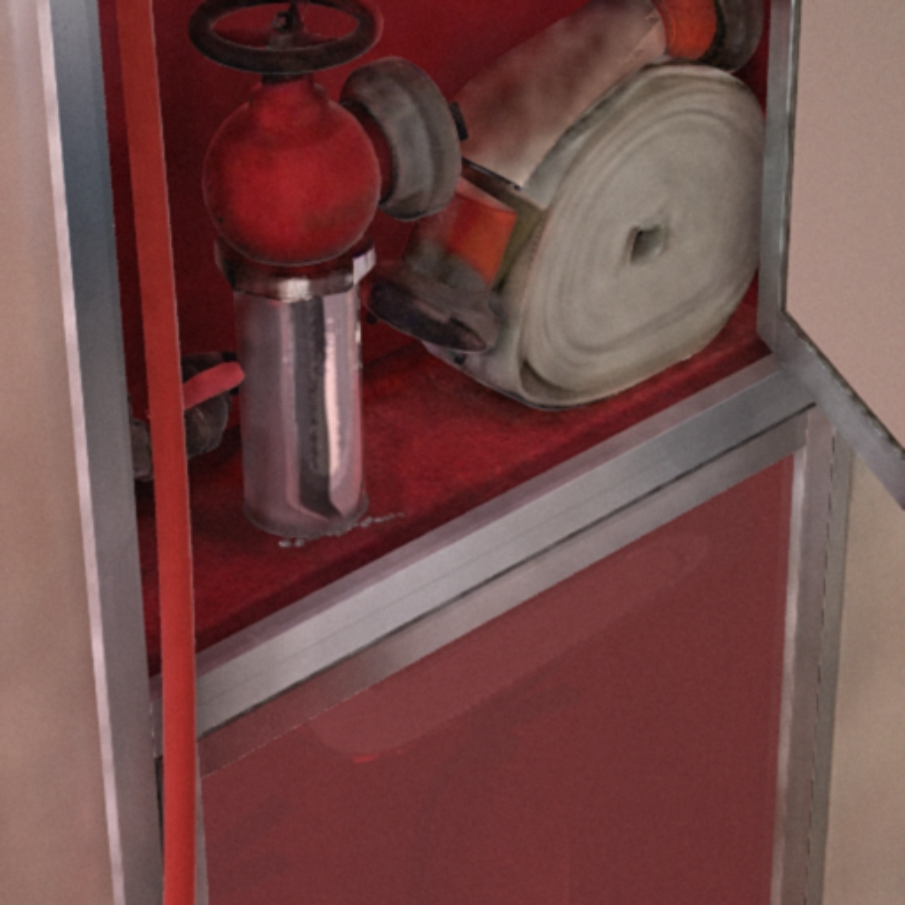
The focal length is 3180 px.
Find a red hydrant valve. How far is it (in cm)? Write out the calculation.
Position in the image: (273, 163)
Opposite edges: (205, 199), (460, 162)
Apparent size = √((460 − 205)² + (199 − 162)²) = 258 px
Real size ≈ 16.7 cm
Distance = focal length × real size ÷ apparent size = 3180 × 16.7 ÷ 258 = 205.8 cm
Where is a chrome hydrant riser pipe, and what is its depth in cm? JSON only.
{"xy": [297, 395], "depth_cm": 206.7}
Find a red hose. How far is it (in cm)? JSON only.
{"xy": [177, 570], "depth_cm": 192.4}
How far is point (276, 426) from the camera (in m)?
2.083
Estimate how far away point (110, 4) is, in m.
2.016
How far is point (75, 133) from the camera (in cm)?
174.0
